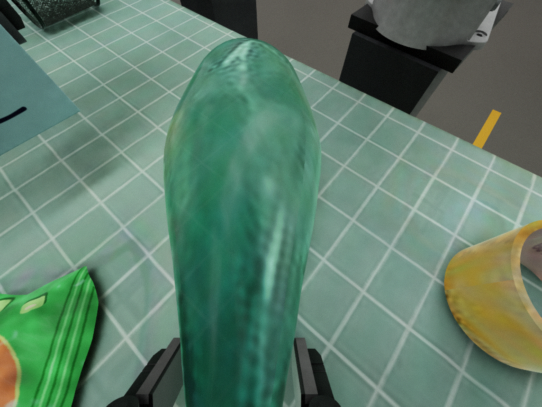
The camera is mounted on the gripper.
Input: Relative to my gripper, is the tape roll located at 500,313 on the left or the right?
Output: right
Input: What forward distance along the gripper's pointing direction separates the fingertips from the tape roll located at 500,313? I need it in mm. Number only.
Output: 15
